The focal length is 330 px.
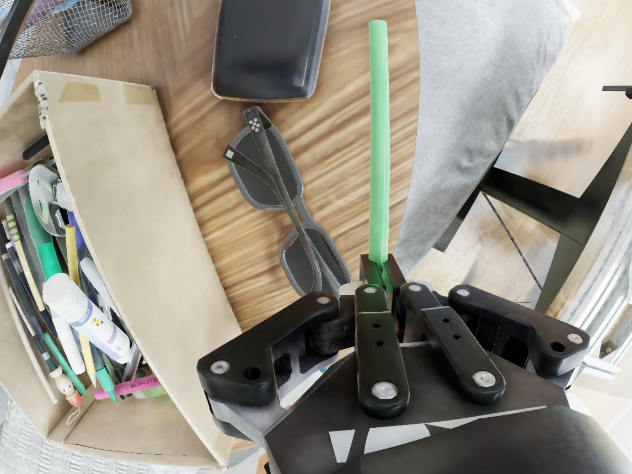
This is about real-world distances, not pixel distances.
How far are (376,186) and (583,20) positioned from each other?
1561 millimetres

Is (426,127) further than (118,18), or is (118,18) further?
(426,127)

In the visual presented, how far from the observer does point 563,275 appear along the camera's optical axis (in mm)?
491

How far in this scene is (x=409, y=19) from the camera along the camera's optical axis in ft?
0.567

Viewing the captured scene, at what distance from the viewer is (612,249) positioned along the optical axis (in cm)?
39.3

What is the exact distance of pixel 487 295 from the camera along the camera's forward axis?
4.53 inches

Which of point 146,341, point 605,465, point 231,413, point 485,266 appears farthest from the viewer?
point 485,266

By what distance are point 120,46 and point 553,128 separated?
1405 millimetres

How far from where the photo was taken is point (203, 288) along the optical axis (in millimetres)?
210

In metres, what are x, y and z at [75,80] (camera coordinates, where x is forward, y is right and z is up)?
(0.118, -0.116, 0.073)

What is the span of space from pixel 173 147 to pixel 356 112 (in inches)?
4.89

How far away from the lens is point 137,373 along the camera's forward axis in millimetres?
259

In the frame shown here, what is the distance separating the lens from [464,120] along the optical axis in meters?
0.625

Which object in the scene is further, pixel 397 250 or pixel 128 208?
pixel 397 250

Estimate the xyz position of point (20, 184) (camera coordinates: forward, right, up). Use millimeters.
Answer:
(172, -212, 36)

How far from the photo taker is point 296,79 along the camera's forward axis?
0.165 meters

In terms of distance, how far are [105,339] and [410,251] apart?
0.669 meters
